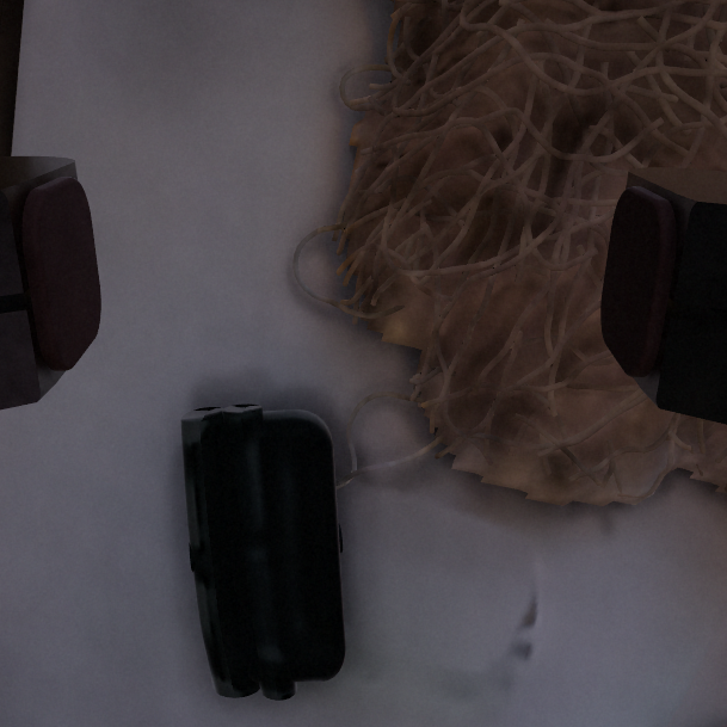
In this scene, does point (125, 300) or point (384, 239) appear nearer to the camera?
point (384, 239)

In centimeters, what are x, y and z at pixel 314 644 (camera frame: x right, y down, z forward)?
(-1.8, 10.4, 27.1)

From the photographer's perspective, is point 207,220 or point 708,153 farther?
point 207,220

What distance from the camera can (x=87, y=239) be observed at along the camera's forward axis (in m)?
0.139

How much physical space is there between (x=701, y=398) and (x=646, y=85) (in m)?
0.122

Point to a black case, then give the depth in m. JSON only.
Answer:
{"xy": [277, 525], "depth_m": 0.260}

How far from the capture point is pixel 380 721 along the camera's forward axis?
0.996 feet

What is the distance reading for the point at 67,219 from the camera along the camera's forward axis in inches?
5.00

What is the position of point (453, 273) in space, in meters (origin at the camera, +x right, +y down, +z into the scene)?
(0.028, -0.027, 0.231)

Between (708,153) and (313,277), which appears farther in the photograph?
(313,277)

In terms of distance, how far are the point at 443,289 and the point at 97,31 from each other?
0.452 feet

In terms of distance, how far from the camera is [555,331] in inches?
9.30

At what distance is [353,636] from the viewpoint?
0.294 m

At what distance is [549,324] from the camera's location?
229 mm

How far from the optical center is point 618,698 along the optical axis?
0.303 metres

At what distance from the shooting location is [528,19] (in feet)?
0.658

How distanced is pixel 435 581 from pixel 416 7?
20.4 cm

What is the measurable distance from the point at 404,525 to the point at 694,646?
13.2cm
